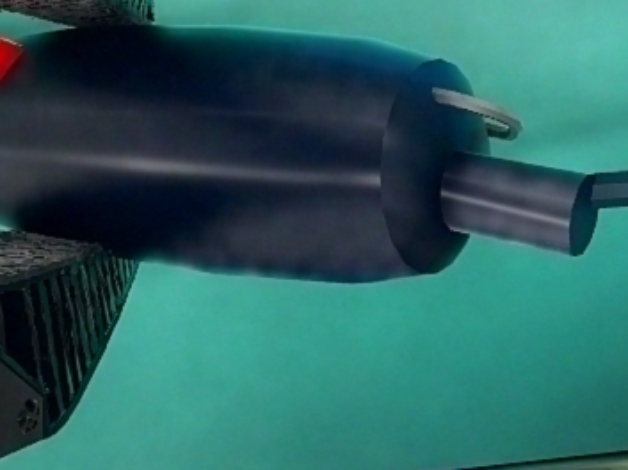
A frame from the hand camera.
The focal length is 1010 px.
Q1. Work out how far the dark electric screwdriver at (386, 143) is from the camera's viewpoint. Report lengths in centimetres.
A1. Looks like 13.6 cm.

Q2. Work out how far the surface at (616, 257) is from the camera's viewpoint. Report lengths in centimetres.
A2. Looks like 24.6 cm.

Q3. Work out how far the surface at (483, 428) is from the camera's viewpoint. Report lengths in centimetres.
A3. Looks like 26.6 cm.

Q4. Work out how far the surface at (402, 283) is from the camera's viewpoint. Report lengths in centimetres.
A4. Looks like 26.0 cm.

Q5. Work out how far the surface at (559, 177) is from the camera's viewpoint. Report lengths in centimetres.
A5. Looks like 13.6 cm.

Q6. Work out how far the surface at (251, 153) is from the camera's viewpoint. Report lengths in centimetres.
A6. Looks like 14.5 cm.

